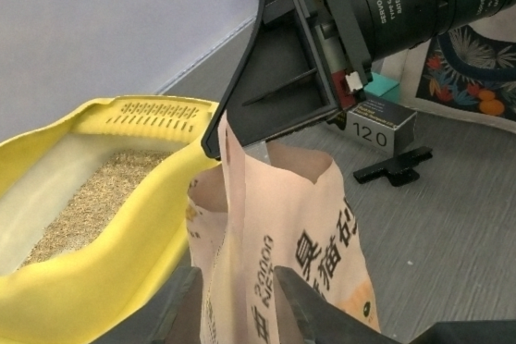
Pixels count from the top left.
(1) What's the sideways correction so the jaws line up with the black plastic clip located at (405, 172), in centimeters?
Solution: right 20.9 centimeters
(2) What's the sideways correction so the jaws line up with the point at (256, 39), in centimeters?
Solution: right 1.4 centimeters
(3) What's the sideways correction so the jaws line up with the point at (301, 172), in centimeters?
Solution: right 4.7 centimeters
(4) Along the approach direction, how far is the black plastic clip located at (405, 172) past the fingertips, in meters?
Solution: around 0.293 meters
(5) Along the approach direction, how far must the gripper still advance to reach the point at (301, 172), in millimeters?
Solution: around 136 millimeters
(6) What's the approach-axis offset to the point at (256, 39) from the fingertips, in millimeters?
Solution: around 145 millimeters
